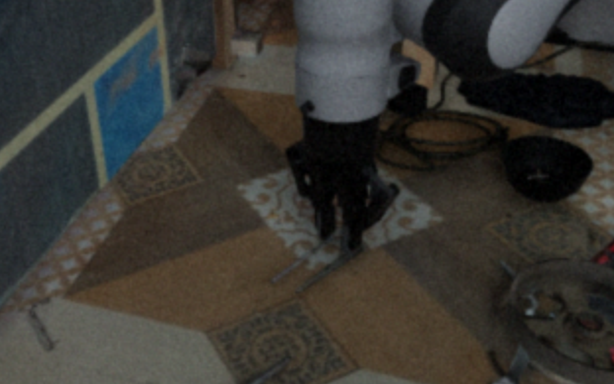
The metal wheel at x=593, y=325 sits 81 cm from the camera.
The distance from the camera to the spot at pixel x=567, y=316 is 82 cm.
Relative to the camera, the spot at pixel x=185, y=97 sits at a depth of 120 cm.
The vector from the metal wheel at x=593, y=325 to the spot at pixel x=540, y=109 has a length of 40 cm.
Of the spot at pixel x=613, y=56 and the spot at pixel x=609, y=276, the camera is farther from the spot at pixel x=613, y=56.
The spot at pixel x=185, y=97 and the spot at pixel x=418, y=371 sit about 60 cm from each other.
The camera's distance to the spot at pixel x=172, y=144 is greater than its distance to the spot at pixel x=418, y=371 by 31 cm.
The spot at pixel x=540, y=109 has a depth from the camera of 113 cm.
